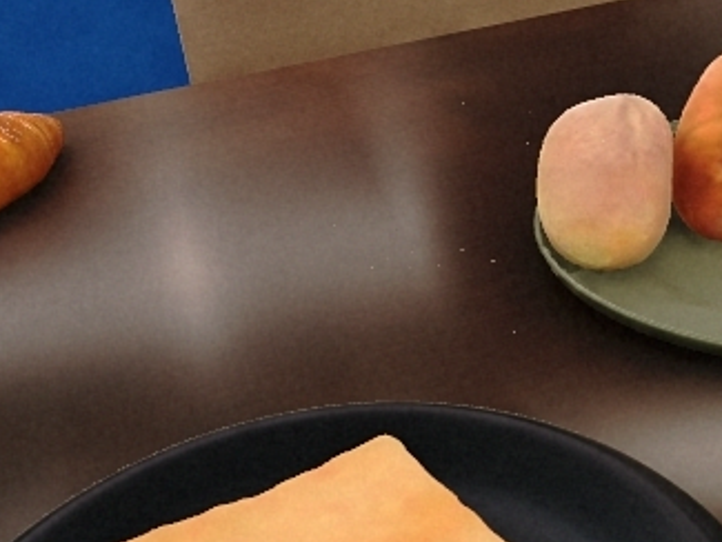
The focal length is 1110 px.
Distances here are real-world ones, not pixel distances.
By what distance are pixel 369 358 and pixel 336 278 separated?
0.261 ft

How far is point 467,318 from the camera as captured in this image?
1.629 ft

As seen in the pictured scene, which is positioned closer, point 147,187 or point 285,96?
point 147,187

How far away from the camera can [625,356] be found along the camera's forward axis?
1.483ft

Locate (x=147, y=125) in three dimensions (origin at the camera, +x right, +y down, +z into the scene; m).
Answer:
(-0.149, -0.101, 0.791)

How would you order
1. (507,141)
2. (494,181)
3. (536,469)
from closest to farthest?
(536,469)
(494,181)
(507,141)

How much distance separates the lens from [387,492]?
36.4 cm

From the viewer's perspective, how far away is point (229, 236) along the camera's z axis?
608 mm

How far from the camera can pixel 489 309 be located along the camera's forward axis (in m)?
0.501

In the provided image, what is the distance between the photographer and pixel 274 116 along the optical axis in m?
0.775

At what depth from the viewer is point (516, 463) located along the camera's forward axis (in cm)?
38.3

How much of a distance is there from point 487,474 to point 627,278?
0.481 ft

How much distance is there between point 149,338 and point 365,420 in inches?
5.83

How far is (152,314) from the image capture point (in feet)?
1.771

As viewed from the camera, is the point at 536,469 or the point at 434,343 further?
the point at 434,343

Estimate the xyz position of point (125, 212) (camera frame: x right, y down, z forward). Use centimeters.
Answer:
(-13.7, -3.4, 65.7)

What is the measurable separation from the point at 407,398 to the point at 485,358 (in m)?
0.041
